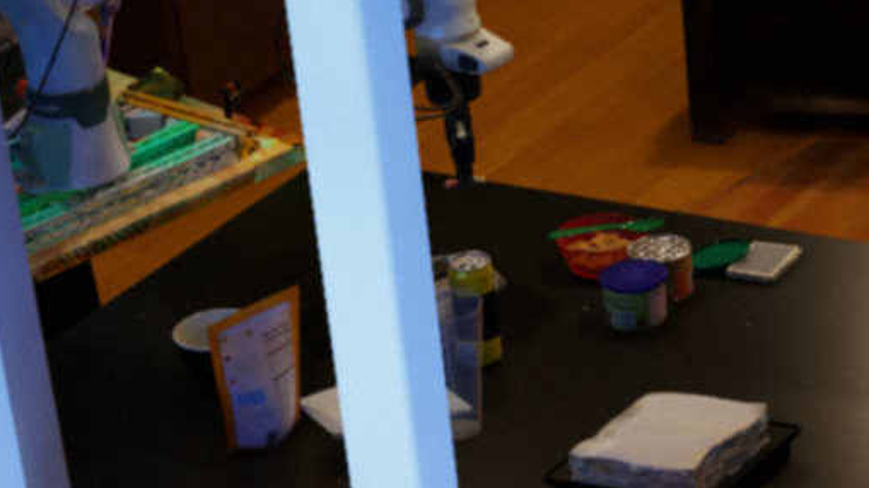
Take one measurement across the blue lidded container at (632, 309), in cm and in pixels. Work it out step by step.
Physical size: about 7.8 cm
Edges: (604, 311), (665, 307)
Size in the image = sqrt((665 - 604)^2 + (311 - 307)^2) = 61 px
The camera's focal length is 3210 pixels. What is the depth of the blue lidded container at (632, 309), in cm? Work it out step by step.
Depth = focal length * physical size / size in the image = 3210 * 7.8 / 61 = 410.5 cm
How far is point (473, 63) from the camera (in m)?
4.21
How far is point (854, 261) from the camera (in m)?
4.24
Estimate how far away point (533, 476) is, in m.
3.83
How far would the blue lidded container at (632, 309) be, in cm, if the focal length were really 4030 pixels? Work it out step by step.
Depth = focal length * physical size / size in the image = 4030 * 7.8 / 61 = 515.3 cm
